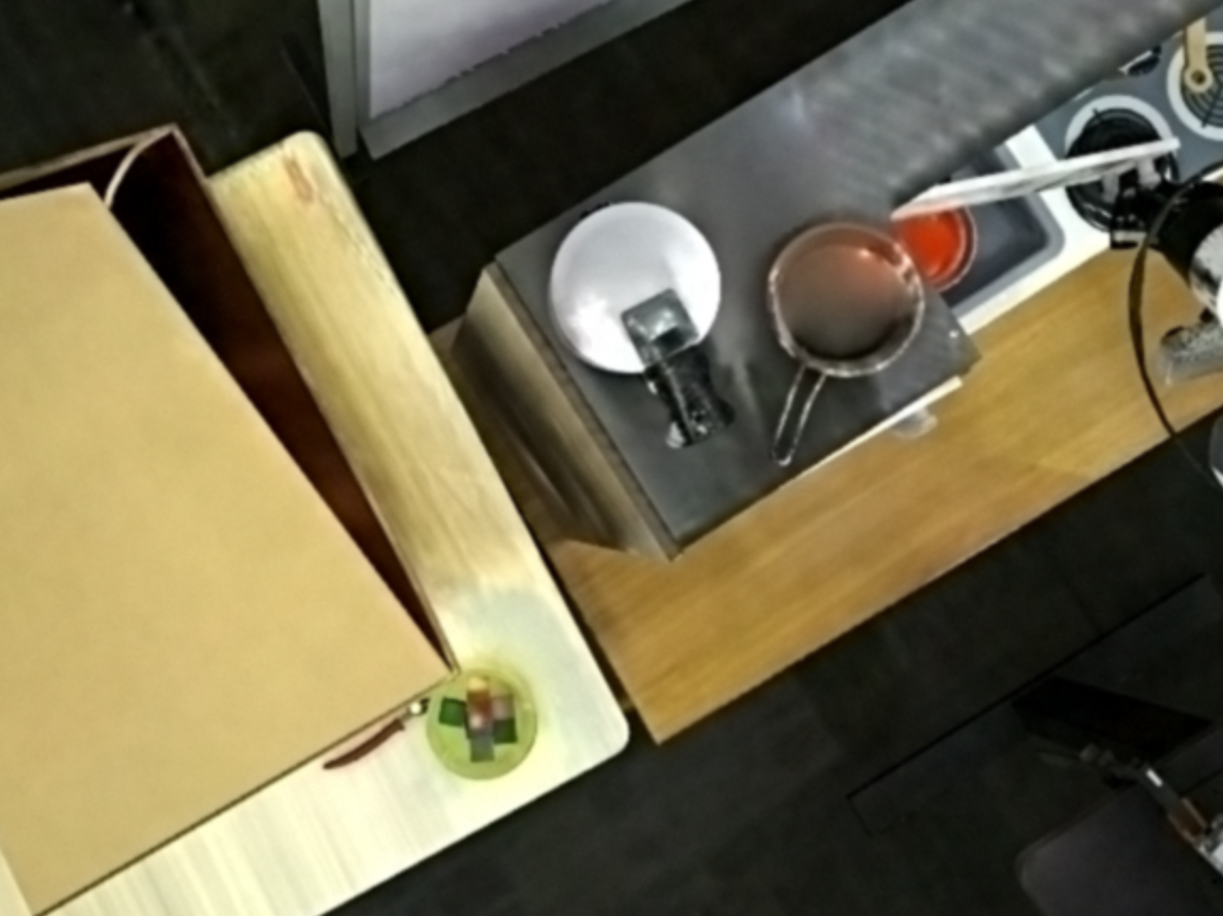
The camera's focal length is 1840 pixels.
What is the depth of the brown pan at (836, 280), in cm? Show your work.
Actual span ≈ 10.9 cm
Opposite edges: (782, 344), (913, 341)
Apparent span = sqrt((913 - 782)^2 + (344 - 341)^2) = 131 px
Depth = focal length * actual span / apparent span = 1840 * 10.9 / 131 = 153.1 cm
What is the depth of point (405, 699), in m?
1.69
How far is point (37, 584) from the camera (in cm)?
169.0
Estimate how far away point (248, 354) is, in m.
1.74
